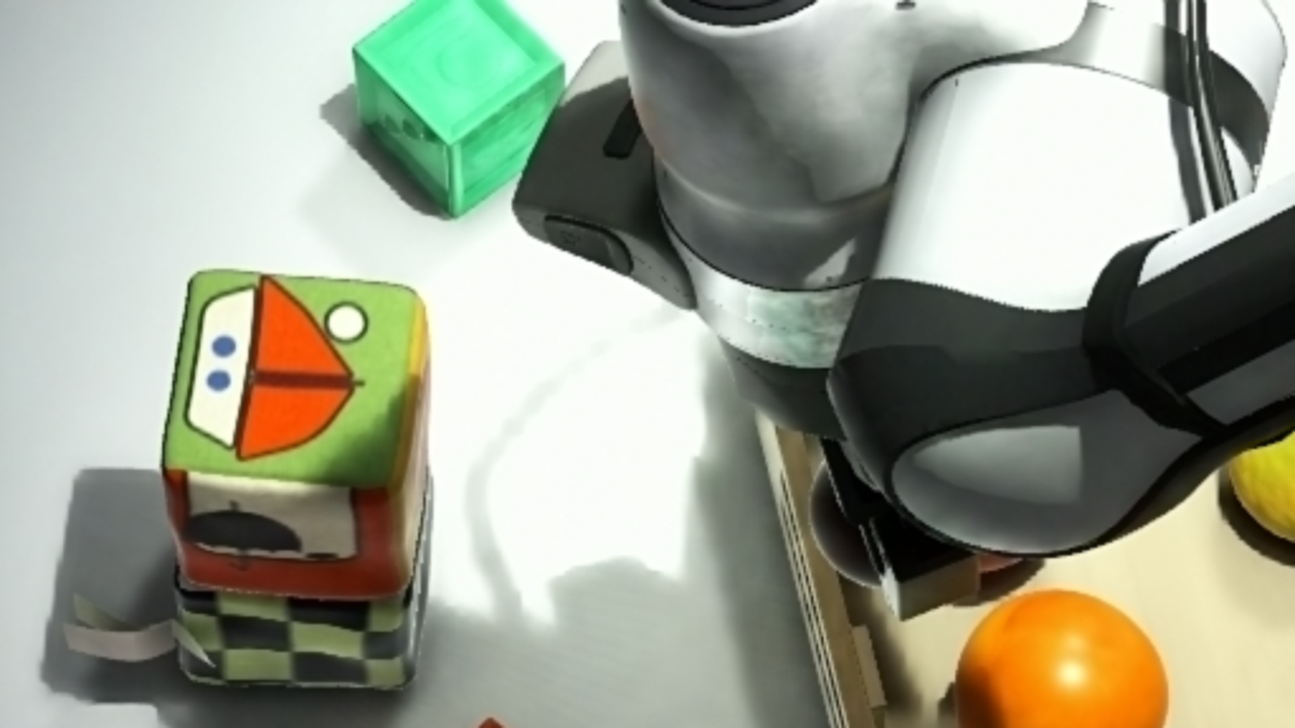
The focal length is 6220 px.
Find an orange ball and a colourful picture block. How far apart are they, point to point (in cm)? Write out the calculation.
Orange ball: at (1058, 714), depth ≈ 205.2 cm
Colourful picture block: at (300, 402), depth ≈ 200.9 cm
Difference in the image plane ≈ 26.7 cm
Depth difference = 205.2 − 200.9 = 4.3 cm
Straight-line distance = √(difference in the image plane² + depth difference²) = √(26.7² + 4.3²) = 27.0 cm
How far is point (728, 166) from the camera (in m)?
1.702
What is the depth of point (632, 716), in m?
2.131
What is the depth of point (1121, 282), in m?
1.597
